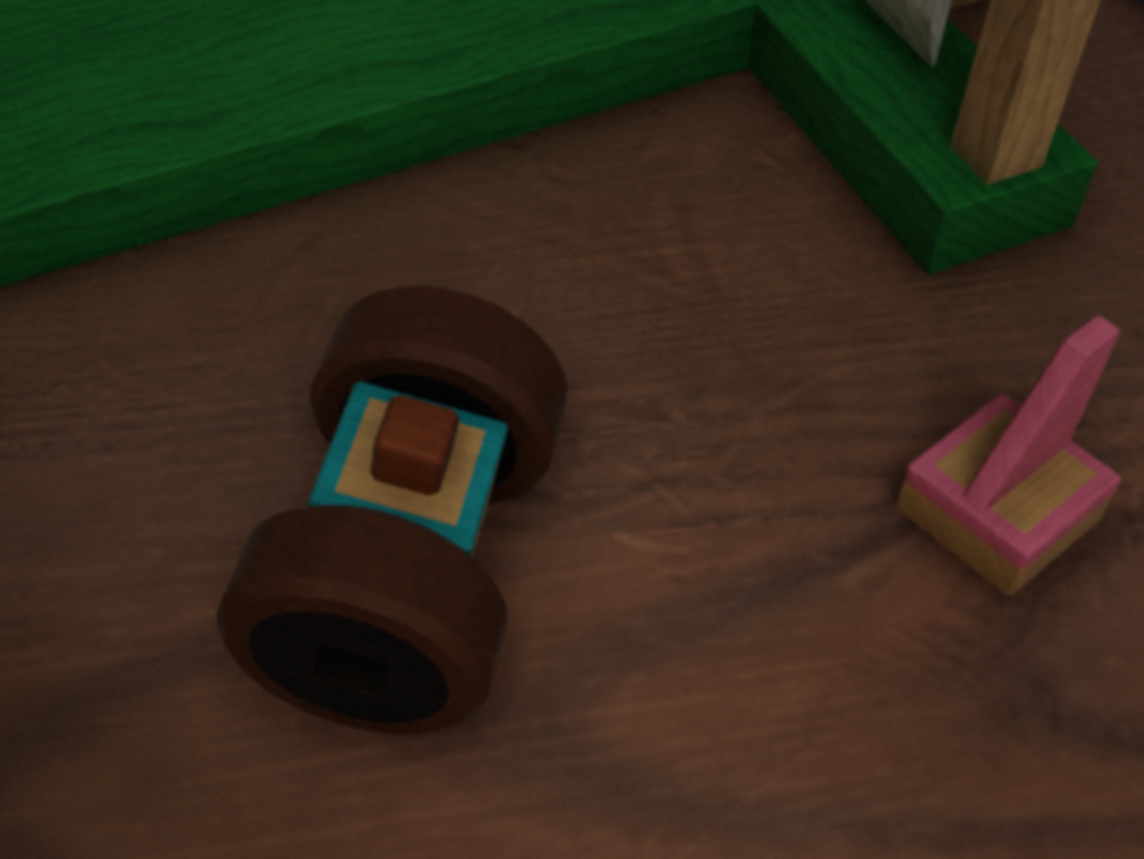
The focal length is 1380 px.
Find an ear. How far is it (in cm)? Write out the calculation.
Location: (1043, 489)
Endpoints: (992, 399), (1093, 525)
Size in the image = √((1093 - 992)² + (525 - 399)²) = 161 px
Real size ≈ 3.4 cm
Distance = focal length · real size / size in the image = 1380 · 3.4 / 161 = 29.1 cm
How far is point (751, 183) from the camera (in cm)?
36.8
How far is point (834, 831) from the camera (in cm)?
25.8
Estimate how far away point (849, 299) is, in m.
0.341
